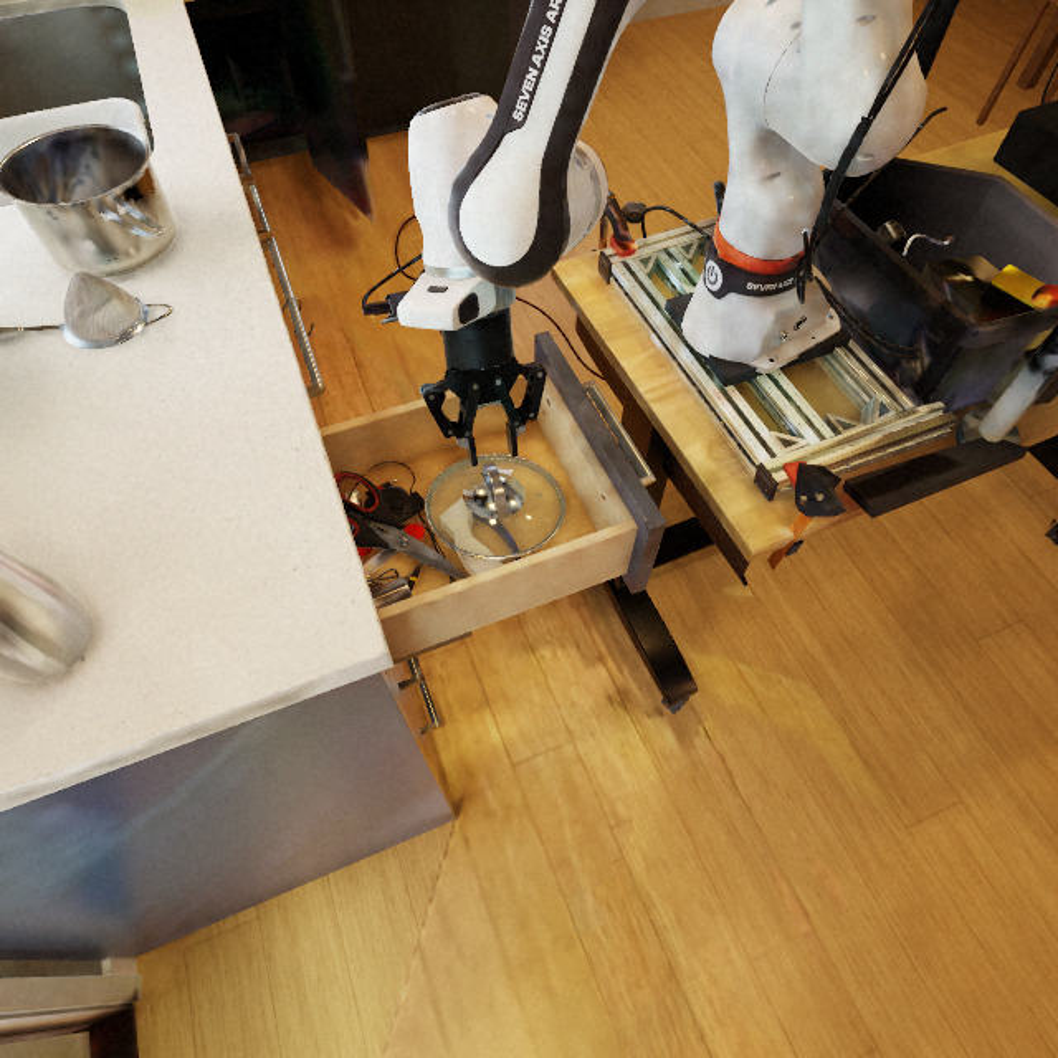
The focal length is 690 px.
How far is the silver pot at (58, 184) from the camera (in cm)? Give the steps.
Real size ≈ 19.5 cm
Edges: (59, 129), (115, 275)
Size in the image = √((115 − 59)² + (275 − 129)²) = 156 px
Depth = focal length × real size / size in the image = 690 × 19.5 / 156 = 86.2 cm
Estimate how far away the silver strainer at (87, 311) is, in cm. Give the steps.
Real size ≈ 8.6 cm
Edges: (83, 348), (92, 274)
Size in the image = √((92 − 83)² + (348 − 274)²) = 75 px
Depth = focal length × real size / size in the image = 690 × 8.6 / 75 = 79.1 cm
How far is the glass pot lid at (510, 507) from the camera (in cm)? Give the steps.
Real size ≈ 17.1 cm
Edges: (425, 507), (564, 507)
Size in the image = 564 − 425 = 139 px
Depth = focal length × real size / size in the image = 690 × 17.1 / 139 = 84.9 cm
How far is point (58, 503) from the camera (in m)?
0.684
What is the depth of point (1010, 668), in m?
1.553
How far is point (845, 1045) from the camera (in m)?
1.188
